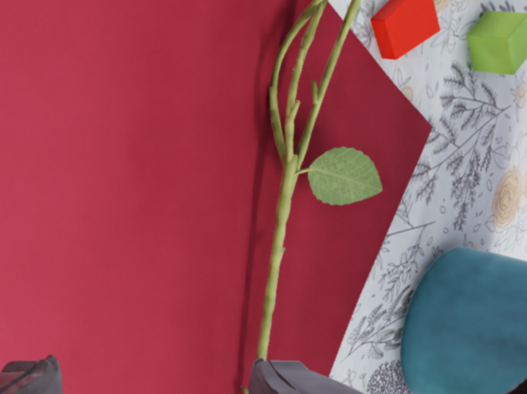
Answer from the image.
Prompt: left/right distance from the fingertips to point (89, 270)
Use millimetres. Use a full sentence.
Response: The lateral move that lines the hand up with point (89, 270) is 26 millimetres to the left.

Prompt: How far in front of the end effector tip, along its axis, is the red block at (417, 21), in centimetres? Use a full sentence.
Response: The forward offset of the red block at (417, 21) from the gripper's fingertips along the gripper's pointing direction is 31.1 centimetres.

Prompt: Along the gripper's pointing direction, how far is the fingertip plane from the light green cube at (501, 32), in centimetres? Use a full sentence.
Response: The light green cube at (501, 32) lies ahead of the gripper tips, along the gripper axis, by 34.6 centimetres.

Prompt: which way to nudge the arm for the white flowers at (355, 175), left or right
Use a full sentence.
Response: Relative to my fingers, the white flowers at (355, 175) is on my right.

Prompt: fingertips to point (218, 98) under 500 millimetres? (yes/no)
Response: yes

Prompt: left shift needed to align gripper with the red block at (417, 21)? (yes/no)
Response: no

